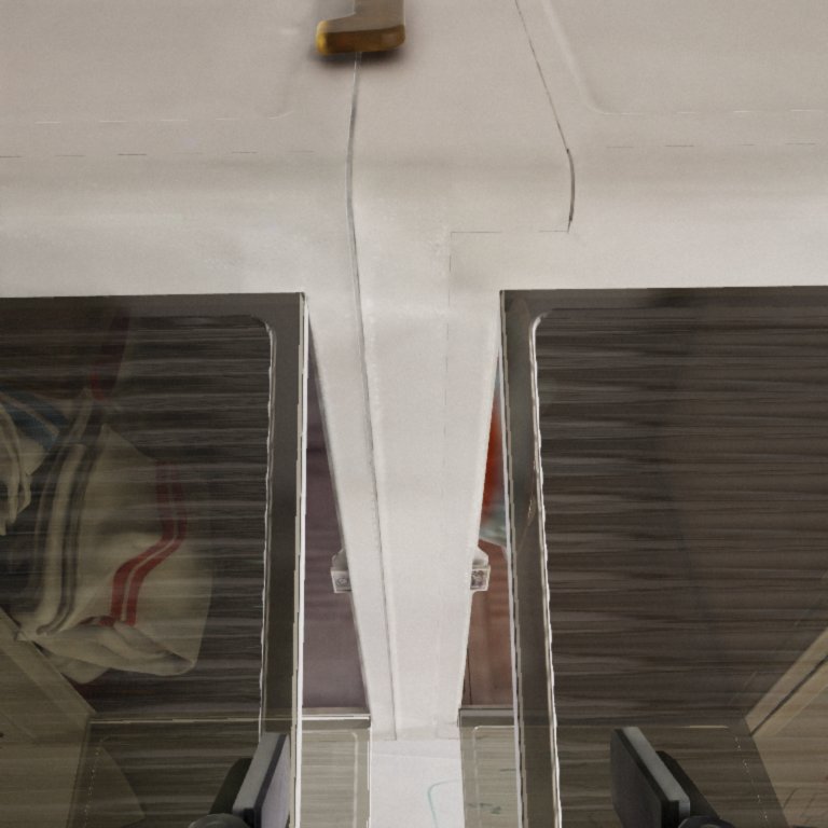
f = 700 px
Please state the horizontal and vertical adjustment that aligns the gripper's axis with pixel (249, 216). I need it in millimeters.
58 to the left, 148 up
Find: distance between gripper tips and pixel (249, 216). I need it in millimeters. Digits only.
159
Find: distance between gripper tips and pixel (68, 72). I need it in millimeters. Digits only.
259
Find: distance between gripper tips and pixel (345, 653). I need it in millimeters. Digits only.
405
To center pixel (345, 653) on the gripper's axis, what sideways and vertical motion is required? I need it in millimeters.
67 to the left, 127 down
